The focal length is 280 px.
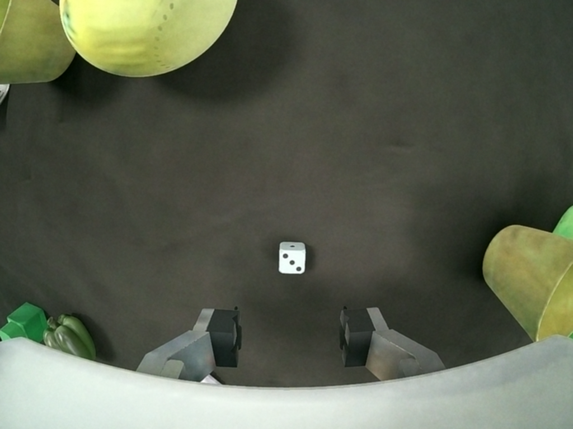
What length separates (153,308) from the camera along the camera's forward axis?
0.196 meters

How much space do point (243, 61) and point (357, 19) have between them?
0.078 metres

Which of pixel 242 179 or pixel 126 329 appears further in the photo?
pixel 126 329

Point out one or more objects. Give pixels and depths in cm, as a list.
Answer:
- dice (293,260): 16.6 cm

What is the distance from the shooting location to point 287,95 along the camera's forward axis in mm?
157

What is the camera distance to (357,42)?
147 mm

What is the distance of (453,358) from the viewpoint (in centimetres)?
21.2

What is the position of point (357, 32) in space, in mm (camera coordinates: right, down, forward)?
(44, -114, 146)

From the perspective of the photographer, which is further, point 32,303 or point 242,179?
point 32,303

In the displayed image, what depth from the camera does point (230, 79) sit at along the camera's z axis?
6.08 inches

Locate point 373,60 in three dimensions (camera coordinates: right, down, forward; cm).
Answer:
(5.4, -9.7, 15.0)

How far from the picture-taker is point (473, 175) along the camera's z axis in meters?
0.168

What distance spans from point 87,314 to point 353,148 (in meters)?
0.267

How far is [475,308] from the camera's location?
0.197 m

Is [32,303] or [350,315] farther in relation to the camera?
[32,303]

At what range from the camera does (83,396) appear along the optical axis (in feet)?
0.143

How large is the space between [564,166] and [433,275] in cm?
17.2

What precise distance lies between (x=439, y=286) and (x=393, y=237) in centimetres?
6.3
